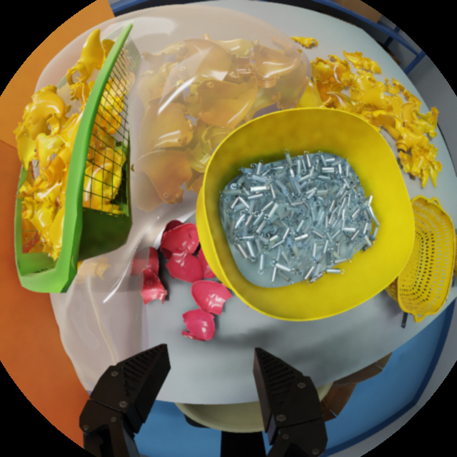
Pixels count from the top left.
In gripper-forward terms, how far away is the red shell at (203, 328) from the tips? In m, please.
Around 0.080 m.
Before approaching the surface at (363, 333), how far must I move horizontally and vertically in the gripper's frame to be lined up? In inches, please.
9.3 in right, 2.5 in down.
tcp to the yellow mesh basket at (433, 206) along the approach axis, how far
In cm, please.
Around 1.6 cm.
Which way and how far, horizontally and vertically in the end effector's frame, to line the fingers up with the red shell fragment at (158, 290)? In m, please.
0.074 m left, 0.032 m up.
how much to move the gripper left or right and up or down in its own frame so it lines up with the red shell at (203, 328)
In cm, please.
1.7 cm left, 1.6 cm down.
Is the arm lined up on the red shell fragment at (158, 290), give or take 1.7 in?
No.
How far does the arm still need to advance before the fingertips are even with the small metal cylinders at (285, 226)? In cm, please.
Around 4.3 cm.
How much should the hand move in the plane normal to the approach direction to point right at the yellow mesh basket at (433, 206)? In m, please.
0.329 m right, 0.141 m up.
